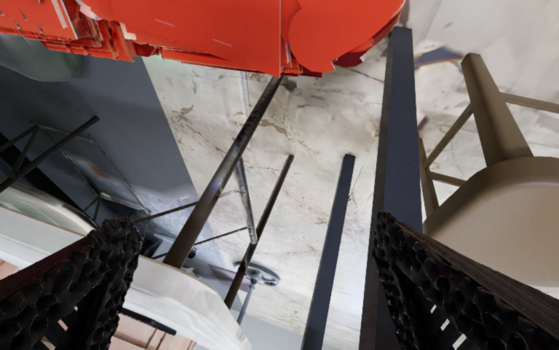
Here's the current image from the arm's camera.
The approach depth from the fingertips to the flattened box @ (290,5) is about 11cm.
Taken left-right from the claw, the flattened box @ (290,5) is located 2cm to the right.
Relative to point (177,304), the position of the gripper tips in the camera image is higher.
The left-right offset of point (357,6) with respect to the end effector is 6cm to the right.
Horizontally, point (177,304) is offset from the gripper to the left.
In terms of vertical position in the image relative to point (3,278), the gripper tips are further up.
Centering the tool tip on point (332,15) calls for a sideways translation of 4cm to the right.
